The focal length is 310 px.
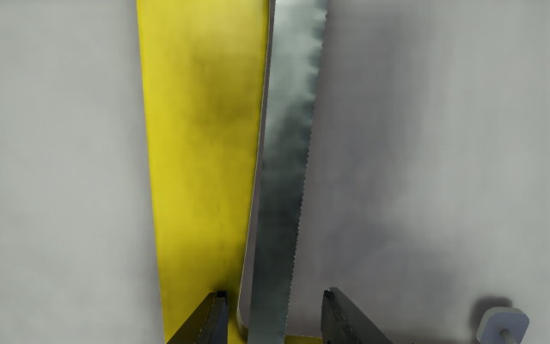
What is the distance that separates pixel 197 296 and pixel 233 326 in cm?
1.5

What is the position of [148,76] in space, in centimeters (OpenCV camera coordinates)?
(-3.0, -2.2, 7.2)

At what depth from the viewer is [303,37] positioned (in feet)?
0.229

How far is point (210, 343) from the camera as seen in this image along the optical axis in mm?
65

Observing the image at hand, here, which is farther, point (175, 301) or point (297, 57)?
point (175, 301)

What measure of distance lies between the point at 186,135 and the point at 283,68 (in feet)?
0.094

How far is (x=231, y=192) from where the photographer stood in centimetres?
8.1

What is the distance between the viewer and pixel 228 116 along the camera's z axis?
0.245ft

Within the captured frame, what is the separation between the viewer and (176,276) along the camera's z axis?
0.299 feet

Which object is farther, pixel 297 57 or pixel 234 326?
pixel 234 326

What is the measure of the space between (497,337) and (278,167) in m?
0.089

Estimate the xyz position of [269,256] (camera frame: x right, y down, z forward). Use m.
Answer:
(-0.002, 0.024, 0.087)

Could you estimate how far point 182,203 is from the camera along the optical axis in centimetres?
8.3

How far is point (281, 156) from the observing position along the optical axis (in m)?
0.078

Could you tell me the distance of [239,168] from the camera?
79 mm

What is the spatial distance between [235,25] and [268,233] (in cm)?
5.2
